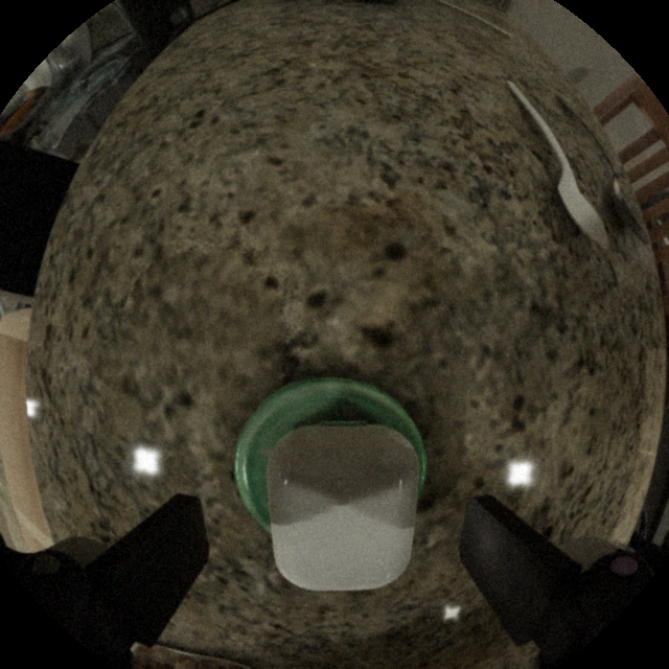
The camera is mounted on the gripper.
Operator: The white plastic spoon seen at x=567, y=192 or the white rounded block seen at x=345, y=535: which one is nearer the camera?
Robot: Between the white plastic spoon seen at x=567, y=192 and the white rounded block seen at x=345, y=535, the one closer to the camera is the white rounded block.
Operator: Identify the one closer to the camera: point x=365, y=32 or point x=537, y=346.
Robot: Measured from the camera, the closer of point x=365, y=32 and point x=537, y=346 is point x=537, y=346.
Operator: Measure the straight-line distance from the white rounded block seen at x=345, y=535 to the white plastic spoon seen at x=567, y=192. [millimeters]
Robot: Going straight from the white rounded block seen at x=345, y=535 to the white plastic spoon seen at x=567, y=192 covers 212 mm.
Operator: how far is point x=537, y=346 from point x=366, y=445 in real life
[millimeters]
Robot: Taking depth into account, point x=366, y=445 and point x=537, y=346 are 99 mm apart.
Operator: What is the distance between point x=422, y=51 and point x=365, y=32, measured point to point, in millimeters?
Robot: As the crow flies, point x=422, y=51 to point x=365, y=32 is 55 mm.
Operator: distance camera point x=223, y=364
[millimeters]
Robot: Point x=223, y=364 has a depth from the camera of 104 mm.
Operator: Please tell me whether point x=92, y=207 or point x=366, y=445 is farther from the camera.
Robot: From the camera's viewpoint, the farther of point x=92, y=207 and point x=366, y=445 is point x=92, y=207.
